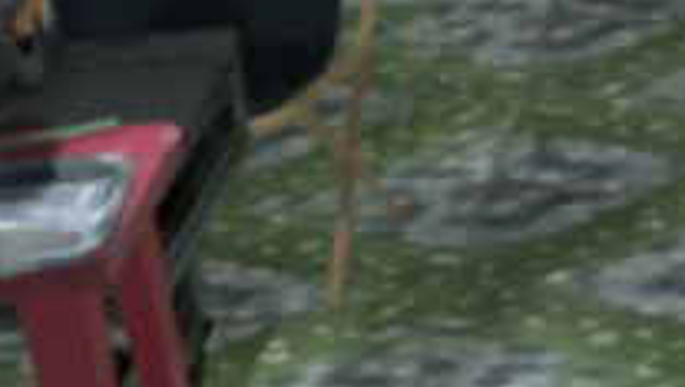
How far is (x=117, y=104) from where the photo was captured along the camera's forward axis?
5113 mm

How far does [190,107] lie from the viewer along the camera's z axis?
5075 millimetres

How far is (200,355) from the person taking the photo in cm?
541.9

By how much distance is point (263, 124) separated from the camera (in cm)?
547.9

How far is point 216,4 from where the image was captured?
5891 mm

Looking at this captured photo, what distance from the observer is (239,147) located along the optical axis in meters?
5.32

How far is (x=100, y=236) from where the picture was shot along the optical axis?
4302mm

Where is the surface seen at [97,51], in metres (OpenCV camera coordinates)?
(-0.263, -0.153, 5.327)

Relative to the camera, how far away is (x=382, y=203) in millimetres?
5930

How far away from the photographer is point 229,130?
5317 millimetres

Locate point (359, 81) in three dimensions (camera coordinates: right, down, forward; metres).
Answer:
(0.019, -0.132, 5.829)

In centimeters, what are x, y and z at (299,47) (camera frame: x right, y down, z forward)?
(-5.0, -17.1, 583.1)
